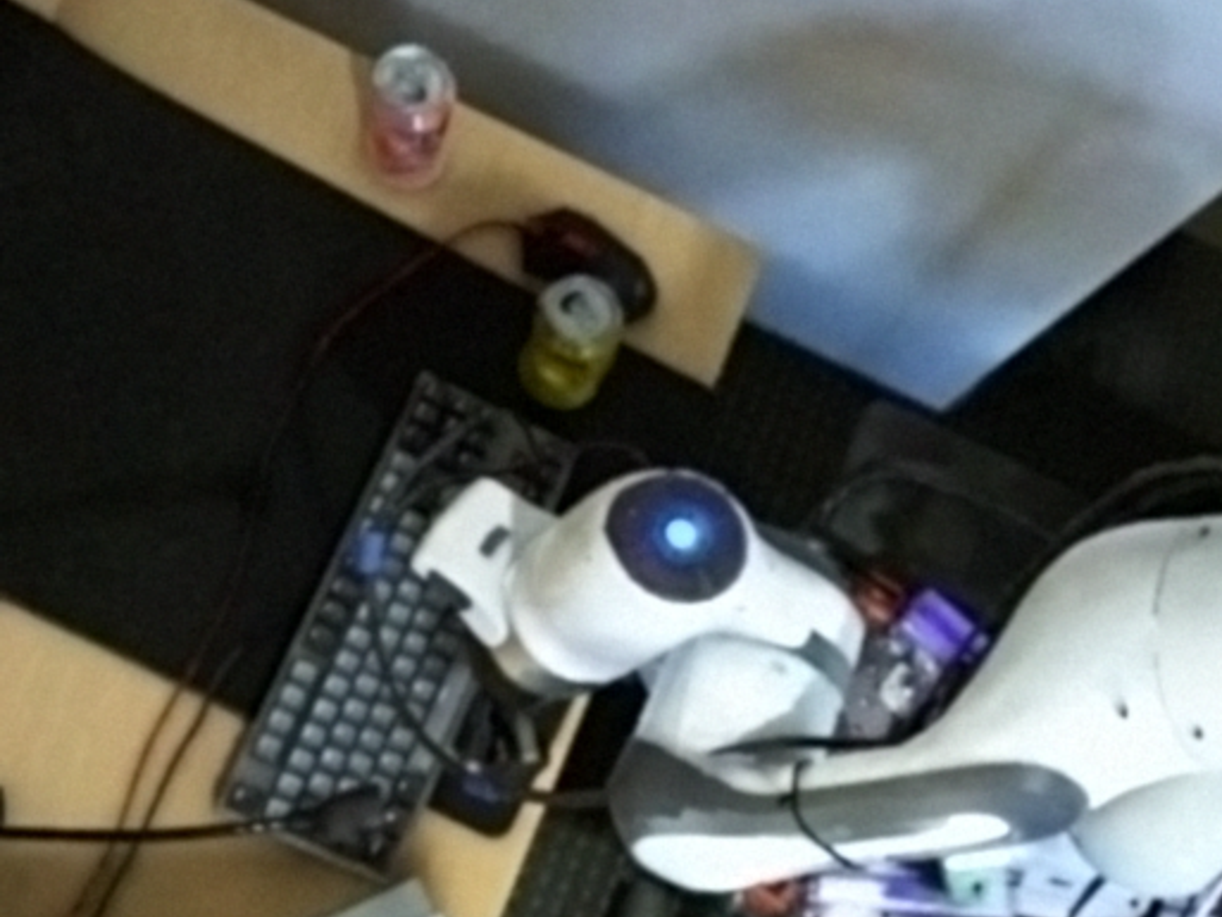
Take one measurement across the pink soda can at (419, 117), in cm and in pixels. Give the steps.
Real size ~ 5.7 cm
Opposite edges: (369, 112), (447, 121)
Size in the image = sqrt((447 - 369)**2 + (121 - 112)**2) = 79 px
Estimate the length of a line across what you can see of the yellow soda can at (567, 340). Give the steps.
Real size ~ 6.2 cm
Opposite edges: (533, 329), (614, 356)
Size in the image = sqrt((614 - 533)**2 + (356 - 329)**2) = 85 px
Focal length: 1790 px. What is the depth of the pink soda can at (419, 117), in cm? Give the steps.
Depth = focal length * real size / size in the image = 1790 * 5.7 / 79 = 129.2 cm
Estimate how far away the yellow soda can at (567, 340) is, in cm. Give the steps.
Depth = focal length * real size / size in the image = 1790 * 6.2 / 85 = 130.6 cm
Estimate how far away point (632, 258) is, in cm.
142.2
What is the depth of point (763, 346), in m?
2.345
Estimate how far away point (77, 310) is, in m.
1.315
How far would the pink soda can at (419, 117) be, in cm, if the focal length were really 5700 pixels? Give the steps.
Depth = focal length * real size / size in the image = 5700 * 5.7 / 79 = 411.3 cm
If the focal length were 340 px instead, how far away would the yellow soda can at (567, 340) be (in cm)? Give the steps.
Depth = focal length * real size / size in the image = 340 * 6.2 / 85 = 24.8 cm
